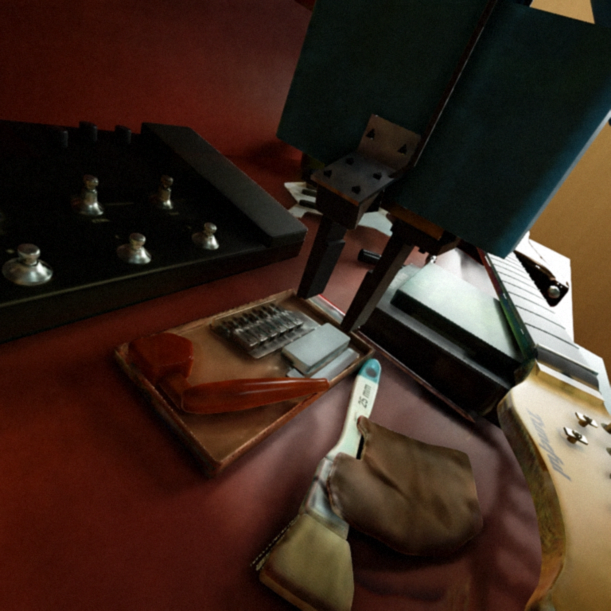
Give me the depth of the guitar bridge at (266, 331). Report lengths in m. Tell me briefly.

Estimated at 0.269 metres.

Would the screwdriver at (456, 408) be more than 0.4 metres from the camera in this shot? True or false?

false

Which is at a greater distance from the camera, the spot at (585, 289) or the paint brush at (308, 573)? Answer in a sentence.

That would be the spot at (585, 289).

Less than 0.076 metres between the lens and the spot at (134, 516)? True or false?

false

Which is closer: the spot at (171, 154), the brown rag at (433, 480)? Answer in a sentence.

The brown rag at (433, 480) is closest.

In this image, which is closer: the spot at (245, 20) or the spot at (144, 258)? Answer in a sentence.

The spot at (144, 258) is closer to the camera.

I wonder if the spot at (458, 479) is further away from the camera than the spot at (261, 307). True or false?

false

